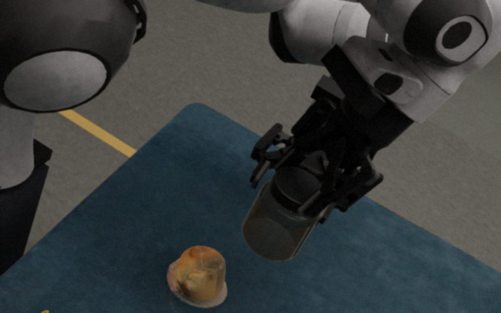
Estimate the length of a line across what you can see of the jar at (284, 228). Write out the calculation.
Physical span ≈ 7.7 cm
Endpoints: (250, 208), (304, 241)
Span in the image = √((304 − 250)² + (241 − 208)²) = 63 px
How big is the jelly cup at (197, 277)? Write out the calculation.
Physical span ≈ 8.7 cm
Endpoints: (197, 245), (197, 307)
Span in the image = 307 − 245 = 62 px
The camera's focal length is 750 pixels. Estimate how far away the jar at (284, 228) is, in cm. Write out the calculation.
Distance = focal length × physical span / span in the image = 750 × 7.7 / 63 = 91.7 cm
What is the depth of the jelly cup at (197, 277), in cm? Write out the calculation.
Distance = focal length × physical span / span in the image = 750 × 8.7 / 62 = 105.2 cm
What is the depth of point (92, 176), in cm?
233.5
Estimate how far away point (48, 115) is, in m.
2.478
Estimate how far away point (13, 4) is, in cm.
46.2
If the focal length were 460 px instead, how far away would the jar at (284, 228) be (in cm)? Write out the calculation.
Distance = focal length × physical span / span in the image = 460 × 7.7 / 63 = 56.2 cm
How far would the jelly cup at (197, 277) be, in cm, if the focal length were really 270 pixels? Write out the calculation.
Distance = focal length × physical span / span in the image = 270 × 8.7 / 62 = 37.9 cm
